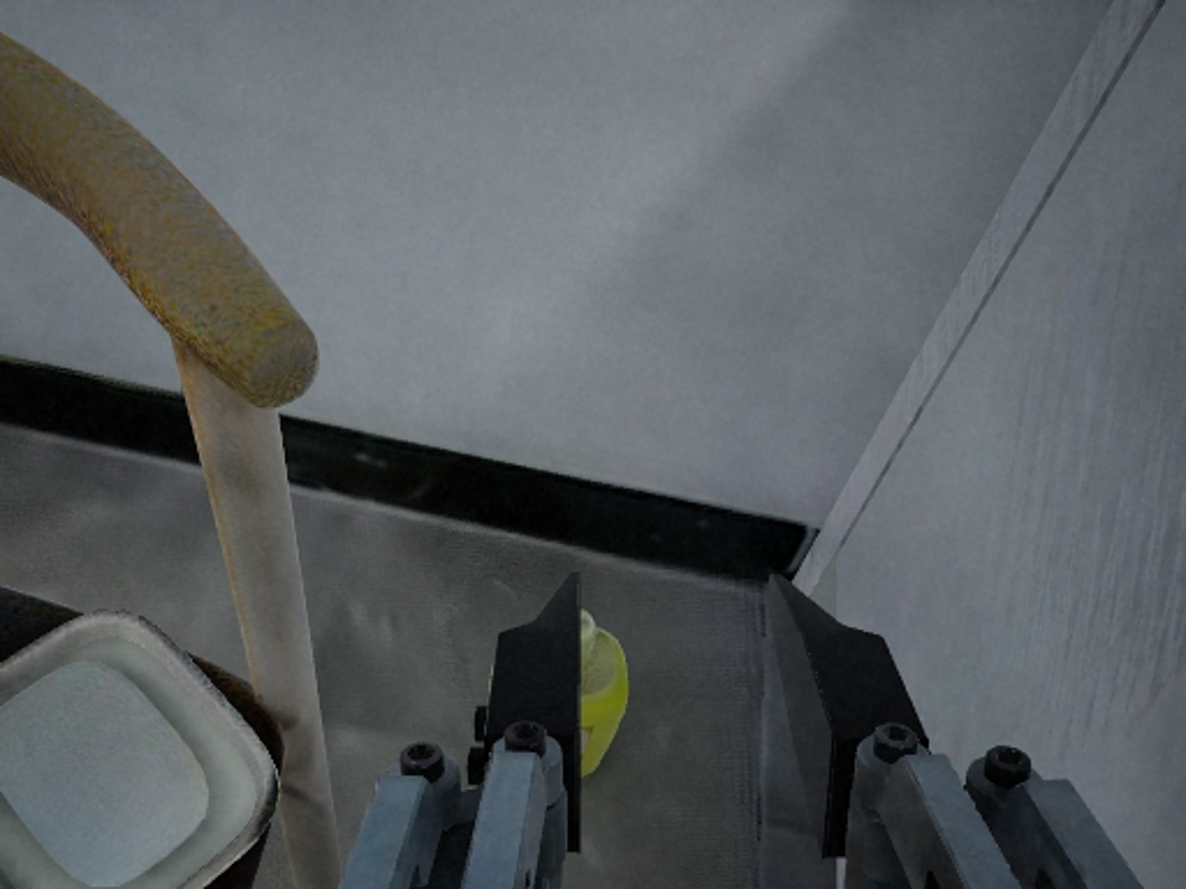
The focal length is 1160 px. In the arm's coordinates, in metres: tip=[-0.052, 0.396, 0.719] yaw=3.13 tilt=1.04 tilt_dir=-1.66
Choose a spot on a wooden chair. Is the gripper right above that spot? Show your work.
Wooden chair: at (211, 283)
Spot straight below the gripper: below the image
Error right in the image ~ -0.109 m
Error up in the image ~ 0.110 m
Image right, in the arm's axes = (cos(yaw), sin(yaw)) = (cos(3.13), sin(3.13)) = (-1.000, 0.012)
Image up, in the arm's axes = (-sin(yaw), cos(yaw)) = (-0.012, -1.000)
Move = error right * image right + error up * image up = -0.109 * (-1.000, 0.012) + 0.110 * (-0.012, -1.000) = (0.108, -0.111) m
New position = tip + move = (-0.052, 0.396) + (0.108, -0.111) = (0.056, 0.285) m
Distance to move = sqrt(0.108**2 + (-0.111)**2) = 0.155 m
Lined up (within 0.02 m)? 0.155 >= 0.02, so no
